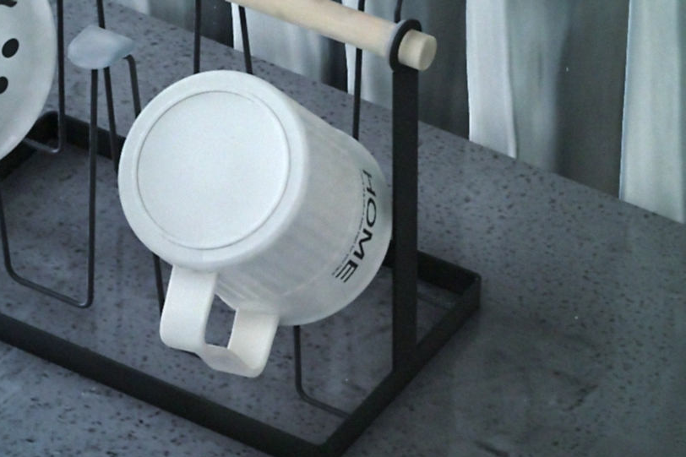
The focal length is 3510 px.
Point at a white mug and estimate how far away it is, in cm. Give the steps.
Position in the image: (271, 238)
Edges: (162, 340), (311, 112)
Span in the image = √((311 - 162)² + (340 - 112)²) = 272 px
Physical span ≈ 10.1 cm
Distance = focal length × physical span / span in the image = 3510 × 10.1 / 272 = 130.3 cm
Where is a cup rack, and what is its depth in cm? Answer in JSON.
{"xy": [361, 32], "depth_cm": 132.4}
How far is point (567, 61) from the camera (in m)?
1.547
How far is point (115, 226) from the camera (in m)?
1.516
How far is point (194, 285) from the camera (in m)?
1.301
